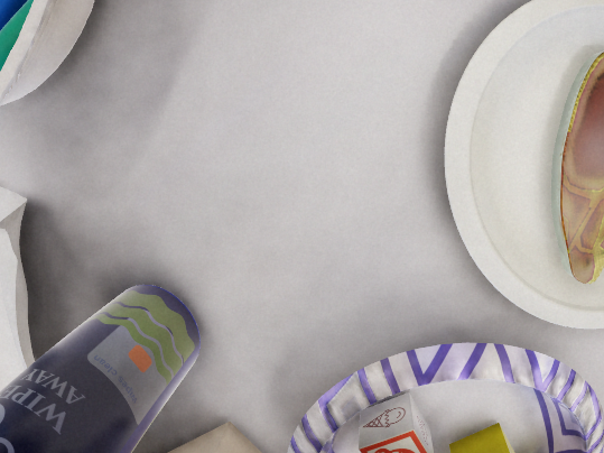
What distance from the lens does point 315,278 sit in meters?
0.188

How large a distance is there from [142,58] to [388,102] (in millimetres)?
112

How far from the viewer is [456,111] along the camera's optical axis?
14.6 centimetres

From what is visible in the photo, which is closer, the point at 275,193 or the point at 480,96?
the point at 480,96

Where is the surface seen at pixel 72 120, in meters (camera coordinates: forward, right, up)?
(0.192, -0.117, 0.052)

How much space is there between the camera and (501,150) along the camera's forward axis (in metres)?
0.158

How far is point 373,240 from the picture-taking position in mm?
179

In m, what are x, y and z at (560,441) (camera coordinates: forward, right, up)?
(0.164, 0.123, -0.107)

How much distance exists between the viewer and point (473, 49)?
153 millimetres

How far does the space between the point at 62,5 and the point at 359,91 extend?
129 millimetres

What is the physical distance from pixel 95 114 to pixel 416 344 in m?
0.187

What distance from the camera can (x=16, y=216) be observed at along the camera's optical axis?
18.4cm

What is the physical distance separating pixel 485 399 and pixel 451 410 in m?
0.018

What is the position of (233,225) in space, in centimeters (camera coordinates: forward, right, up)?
(18.9, -3.0, 0.0)

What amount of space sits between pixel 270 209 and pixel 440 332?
9.4 cm

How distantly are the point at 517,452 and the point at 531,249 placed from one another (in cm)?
11.8

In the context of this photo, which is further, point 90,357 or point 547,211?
point 547,211

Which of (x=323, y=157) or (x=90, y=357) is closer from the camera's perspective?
(x=90, y=357)

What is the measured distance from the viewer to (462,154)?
0.489ft

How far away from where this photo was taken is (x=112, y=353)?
14.5 cm

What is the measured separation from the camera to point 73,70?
0.186 m
